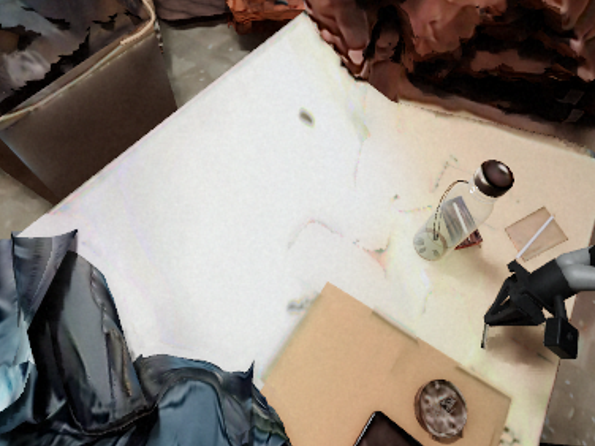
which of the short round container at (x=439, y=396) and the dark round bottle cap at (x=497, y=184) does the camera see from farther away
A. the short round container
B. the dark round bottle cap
A
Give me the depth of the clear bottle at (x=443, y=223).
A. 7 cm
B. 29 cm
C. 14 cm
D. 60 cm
D
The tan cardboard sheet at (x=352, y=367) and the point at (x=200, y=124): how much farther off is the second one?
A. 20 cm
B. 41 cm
A
